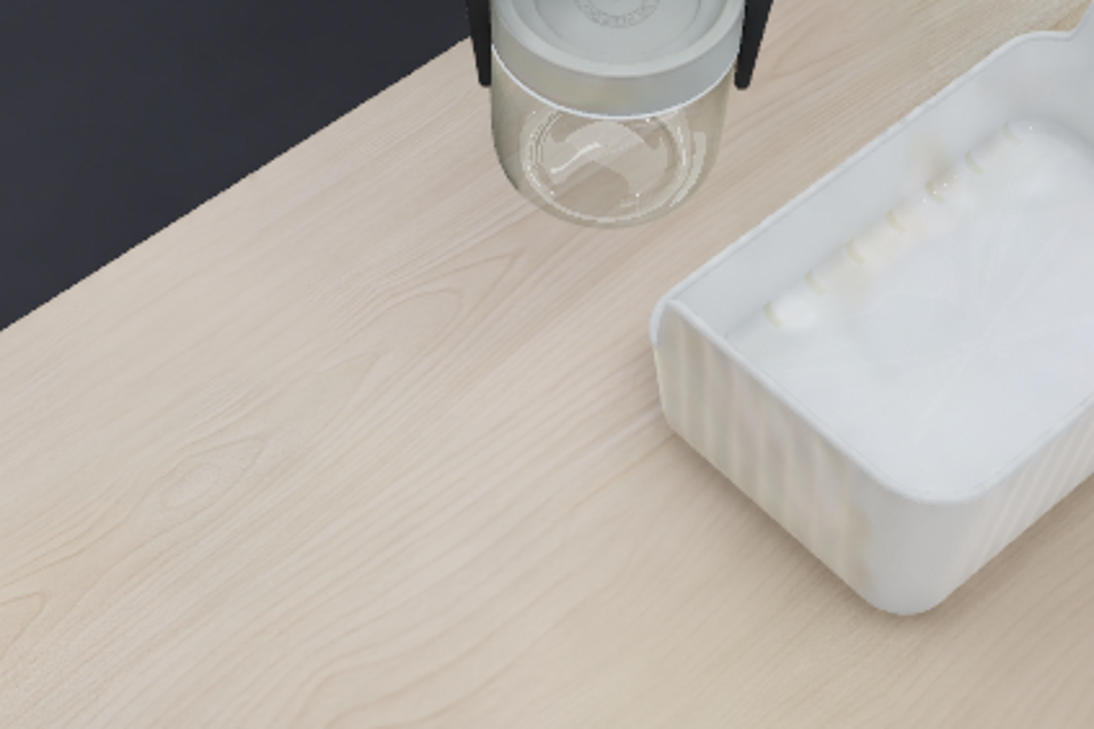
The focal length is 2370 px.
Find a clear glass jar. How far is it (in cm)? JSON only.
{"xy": [645, 158], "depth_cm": 73.9}
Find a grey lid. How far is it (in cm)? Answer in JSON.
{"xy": [634, 21], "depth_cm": 72.8}
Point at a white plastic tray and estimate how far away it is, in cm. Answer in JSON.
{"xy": [1020, 275], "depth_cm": 90.6}
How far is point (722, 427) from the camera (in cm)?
82.8
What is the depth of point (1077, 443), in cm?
79.0
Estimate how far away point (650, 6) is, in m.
0.732
